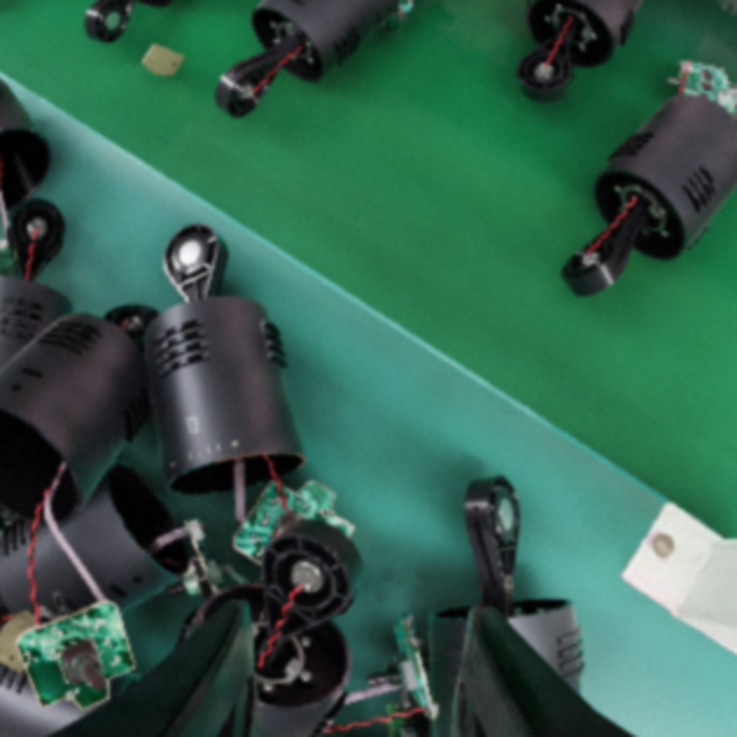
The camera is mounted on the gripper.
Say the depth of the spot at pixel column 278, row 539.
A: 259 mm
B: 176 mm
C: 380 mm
B
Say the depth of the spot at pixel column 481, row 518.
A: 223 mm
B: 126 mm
A
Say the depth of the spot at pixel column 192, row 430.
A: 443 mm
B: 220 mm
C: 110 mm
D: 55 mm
B
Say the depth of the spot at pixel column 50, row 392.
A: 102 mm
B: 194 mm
B
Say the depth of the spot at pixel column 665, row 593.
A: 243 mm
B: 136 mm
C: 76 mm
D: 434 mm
A
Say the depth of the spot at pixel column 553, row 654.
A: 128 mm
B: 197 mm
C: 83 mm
B
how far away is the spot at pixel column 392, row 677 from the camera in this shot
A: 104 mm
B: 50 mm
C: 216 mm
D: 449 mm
C
